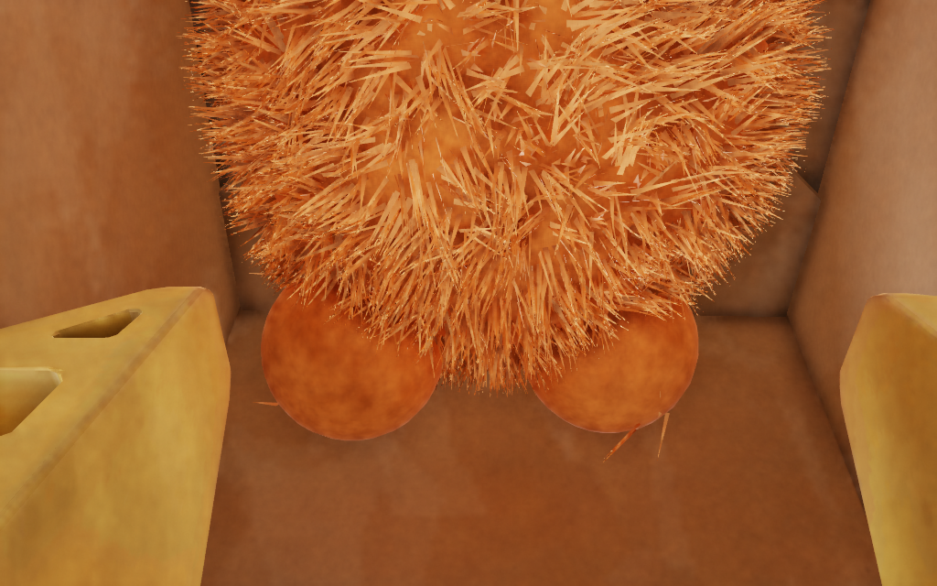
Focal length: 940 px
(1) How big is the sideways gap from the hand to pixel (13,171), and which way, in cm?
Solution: Close to 6.3 centimetres to the left.
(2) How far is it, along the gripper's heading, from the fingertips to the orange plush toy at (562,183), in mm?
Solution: 29 millimetres or so.
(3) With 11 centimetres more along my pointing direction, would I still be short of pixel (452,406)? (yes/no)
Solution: no
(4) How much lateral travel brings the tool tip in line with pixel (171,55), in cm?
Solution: About 6.1 centimetres to the left, I think.
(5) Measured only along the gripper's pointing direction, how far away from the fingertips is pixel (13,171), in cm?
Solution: 2.7 centimetres from the fingertips.
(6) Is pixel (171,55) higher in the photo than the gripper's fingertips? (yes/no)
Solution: Yes.
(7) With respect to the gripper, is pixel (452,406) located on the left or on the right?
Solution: For pixel (452,406), it's left.
